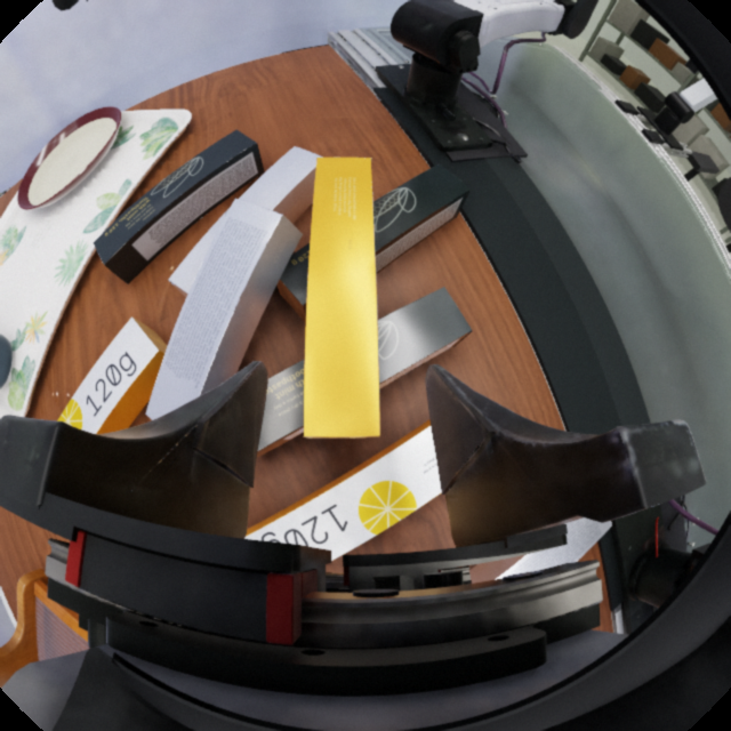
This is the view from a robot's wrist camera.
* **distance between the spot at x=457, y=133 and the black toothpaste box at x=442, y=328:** 26.0 cm.
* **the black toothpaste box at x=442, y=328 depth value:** 22.6 cm.
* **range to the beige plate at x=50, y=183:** 28.4 cm.
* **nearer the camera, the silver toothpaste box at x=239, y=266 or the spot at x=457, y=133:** The silver toothpaste box at x=239, y=266.
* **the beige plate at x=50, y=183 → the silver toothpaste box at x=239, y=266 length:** 44.5 cm.
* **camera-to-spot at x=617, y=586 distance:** 22.5 cm.
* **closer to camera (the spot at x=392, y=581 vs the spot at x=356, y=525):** The spot at x=392, y=581.
